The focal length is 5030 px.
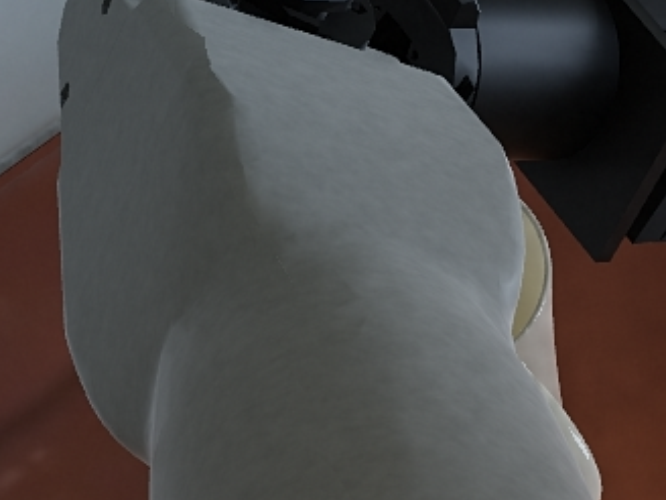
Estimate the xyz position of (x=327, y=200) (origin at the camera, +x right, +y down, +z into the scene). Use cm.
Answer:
(-0.1, -1.2, 122.3)

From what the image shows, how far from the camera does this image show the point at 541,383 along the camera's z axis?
1.609 m

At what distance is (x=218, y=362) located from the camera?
3.862 feet

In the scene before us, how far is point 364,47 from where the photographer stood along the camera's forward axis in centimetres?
135.7

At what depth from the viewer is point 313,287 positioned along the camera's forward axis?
3.896 ft

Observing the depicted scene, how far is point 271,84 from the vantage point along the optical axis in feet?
4.133

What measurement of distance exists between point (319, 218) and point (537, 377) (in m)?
0.395

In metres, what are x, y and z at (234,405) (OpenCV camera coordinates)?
(-0.023, 0.036, 1.157)

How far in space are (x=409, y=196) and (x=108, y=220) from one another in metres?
0.086

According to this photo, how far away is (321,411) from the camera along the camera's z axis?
3.730 ft

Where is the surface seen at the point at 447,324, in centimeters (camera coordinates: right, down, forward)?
(2.7, 1.7, 117.7)

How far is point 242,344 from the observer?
3.858 ft

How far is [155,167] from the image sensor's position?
1258mm

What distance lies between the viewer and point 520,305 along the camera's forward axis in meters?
1.651
